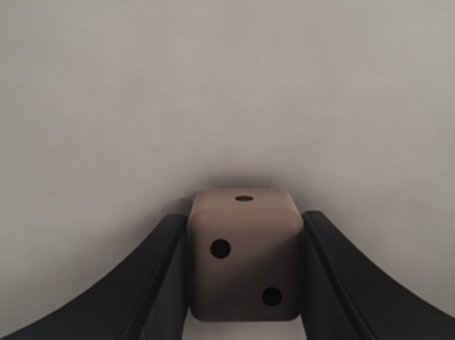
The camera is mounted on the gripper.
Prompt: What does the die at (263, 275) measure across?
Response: 0.029 metres.

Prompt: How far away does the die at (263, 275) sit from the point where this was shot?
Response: 0.110 metres.

